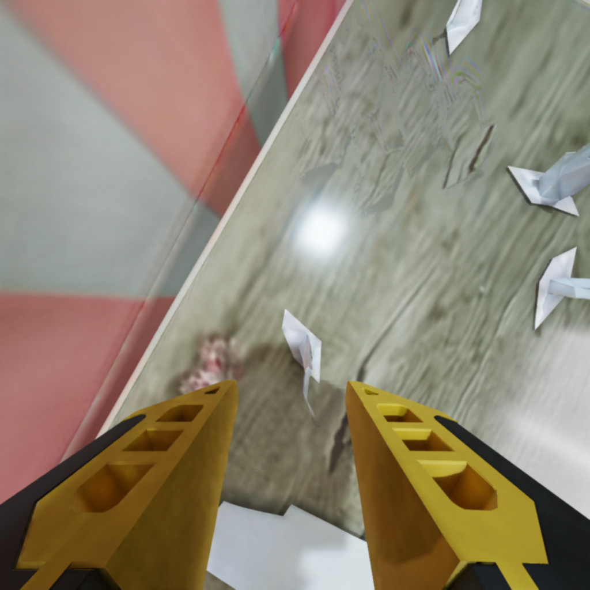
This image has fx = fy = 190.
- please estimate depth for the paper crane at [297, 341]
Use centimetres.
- 13.7 cm.
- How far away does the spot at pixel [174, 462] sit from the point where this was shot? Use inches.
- I'd say 1.6 in.
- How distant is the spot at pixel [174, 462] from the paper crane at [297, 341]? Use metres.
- They're about 0.100 m apart.
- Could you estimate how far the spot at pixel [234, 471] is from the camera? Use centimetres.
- Maybe 13.9 cm.
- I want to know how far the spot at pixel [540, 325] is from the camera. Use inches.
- The depth is 5.4 in.
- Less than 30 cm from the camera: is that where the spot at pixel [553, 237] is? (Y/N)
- Y.
